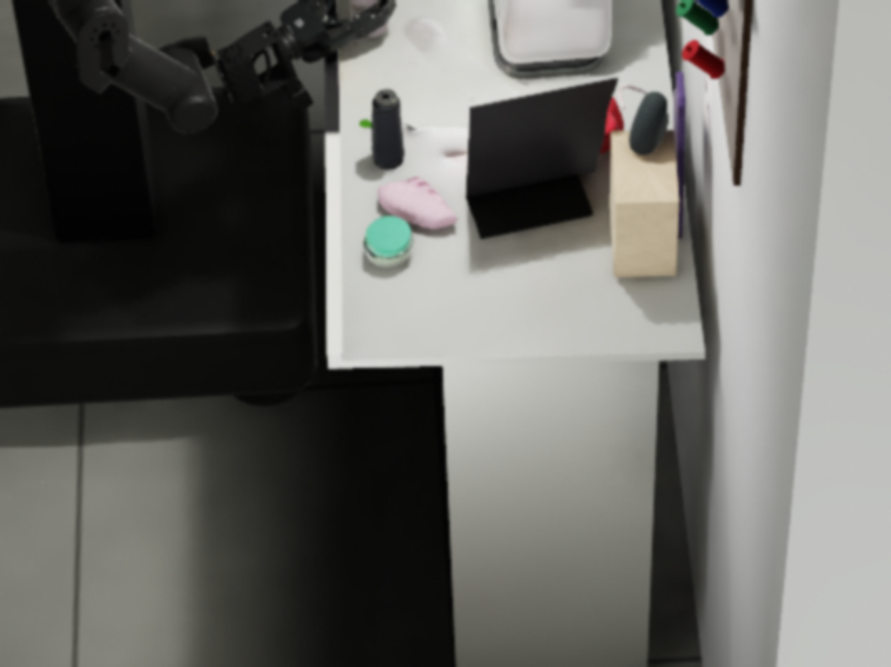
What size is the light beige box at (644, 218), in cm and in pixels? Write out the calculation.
Physical size ≈ 17.5 cm
Edges: (644, 155), (644, 275)
Size in pixels = 275 - 155 = 120 px
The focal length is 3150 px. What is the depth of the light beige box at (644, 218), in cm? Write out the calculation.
Distance from the camera = focal length · physical size / size in pixels = 3150 · 17.5 / 120 = 459.4 cm
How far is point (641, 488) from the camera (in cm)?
458.4
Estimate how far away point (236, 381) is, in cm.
515.2
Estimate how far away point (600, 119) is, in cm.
444.6
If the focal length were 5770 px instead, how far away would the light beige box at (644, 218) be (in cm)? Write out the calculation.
Distance from the camera = focal length · physical size / size in pixels = 5770 · 17.5 / 120 = 841.5 cm
